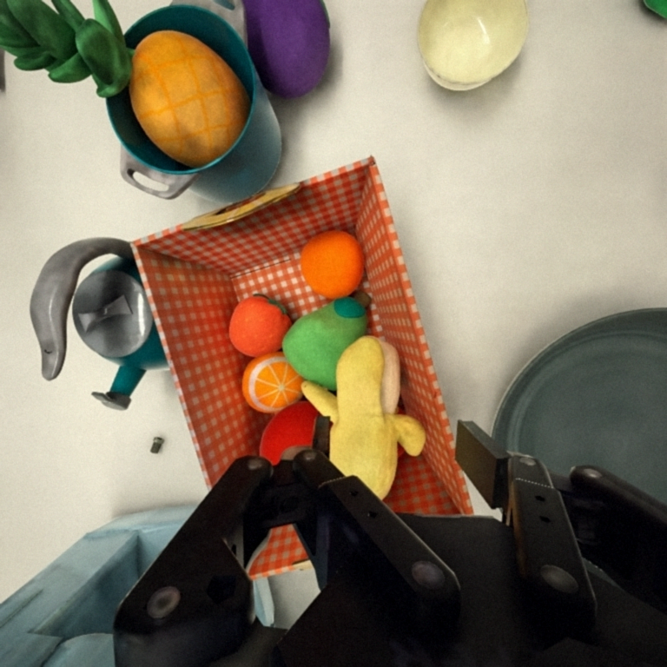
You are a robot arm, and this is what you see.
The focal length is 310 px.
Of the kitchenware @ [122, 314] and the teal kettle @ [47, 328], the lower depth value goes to the teal kettle.
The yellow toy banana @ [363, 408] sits 0.202 m from the camera.
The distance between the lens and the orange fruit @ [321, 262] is 0.250 m.
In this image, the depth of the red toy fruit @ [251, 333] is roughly 0.257 m.
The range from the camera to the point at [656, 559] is 0.084 m.
